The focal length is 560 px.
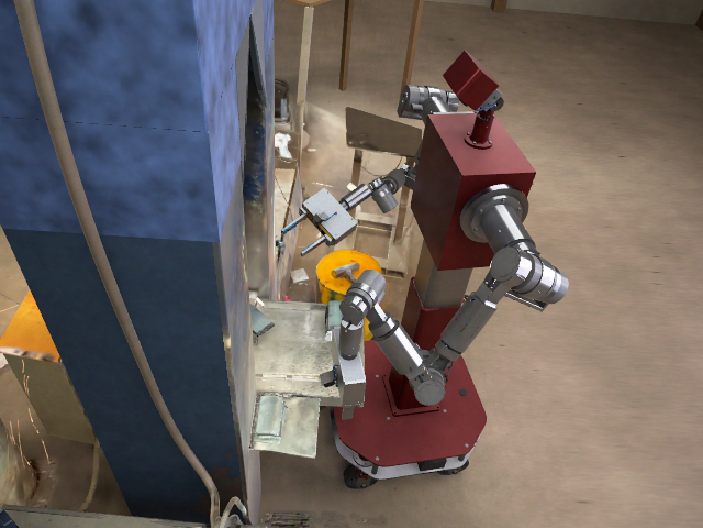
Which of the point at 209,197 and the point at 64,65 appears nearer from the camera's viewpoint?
the point at 64,65

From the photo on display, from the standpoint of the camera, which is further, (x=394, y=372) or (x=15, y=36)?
(x=394, y=372)

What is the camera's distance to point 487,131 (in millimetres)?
1279

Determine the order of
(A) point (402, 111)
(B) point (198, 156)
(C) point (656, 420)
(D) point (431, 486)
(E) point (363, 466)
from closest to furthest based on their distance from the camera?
(B) point (198, 156), (A) point (402, 111), (E) point (363, 466), (D) point (431, 486), (C) point (656, 420)

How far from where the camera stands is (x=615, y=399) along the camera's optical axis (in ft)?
8.11

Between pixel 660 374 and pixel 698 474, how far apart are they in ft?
1.59

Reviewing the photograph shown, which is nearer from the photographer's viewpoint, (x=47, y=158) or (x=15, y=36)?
(x=15, y=36)

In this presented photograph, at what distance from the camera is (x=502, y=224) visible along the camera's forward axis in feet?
3.89

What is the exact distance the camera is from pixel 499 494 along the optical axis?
211.7 cm

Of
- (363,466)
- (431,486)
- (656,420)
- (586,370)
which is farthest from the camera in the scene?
(586,370)

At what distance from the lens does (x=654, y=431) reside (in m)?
2.37

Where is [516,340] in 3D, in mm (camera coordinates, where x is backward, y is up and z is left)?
(-2672, -363, -785)

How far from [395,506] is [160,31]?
184.4 centimetres

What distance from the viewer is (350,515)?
201.5 cm

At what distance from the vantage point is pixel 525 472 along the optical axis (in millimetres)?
2190

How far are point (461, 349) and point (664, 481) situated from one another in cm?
163.0

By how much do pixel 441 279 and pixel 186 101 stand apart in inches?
37.98

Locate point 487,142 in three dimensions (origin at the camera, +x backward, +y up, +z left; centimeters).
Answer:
(-130.3, 28.1, -31.4)

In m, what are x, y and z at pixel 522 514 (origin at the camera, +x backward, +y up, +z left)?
(-2.070, -0.919, -0.628)

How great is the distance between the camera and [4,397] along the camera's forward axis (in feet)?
7.33

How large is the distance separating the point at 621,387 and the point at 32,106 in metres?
2.53

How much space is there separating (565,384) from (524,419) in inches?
11.61

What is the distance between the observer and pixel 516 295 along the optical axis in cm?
113.6
